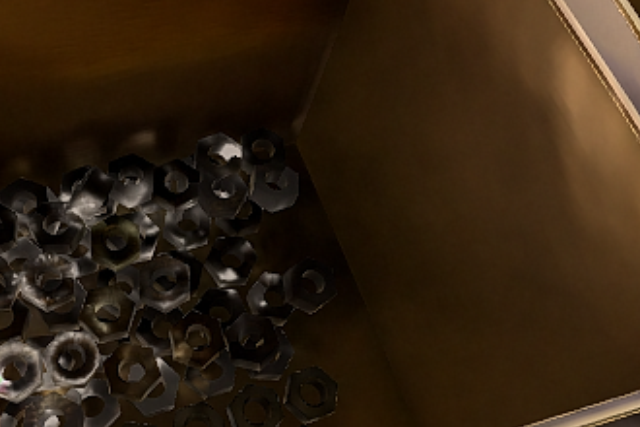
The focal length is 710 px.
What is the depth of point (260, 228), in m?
0.208
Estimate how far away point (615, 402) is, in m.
0.084
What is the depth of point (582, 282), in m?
0.116
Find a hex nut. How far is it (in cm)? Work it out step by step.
Location: (125, 325)
Edges: (86, 293), (127, 334)
Size in pixels = sqrt((127 - 86)^2 + (334 - 293)^2) = 58 px
Real size: about 1.5 cm
Depth = focal length * real size / size in pixels = 710 * 1.5 / 58 = 18.4 cm
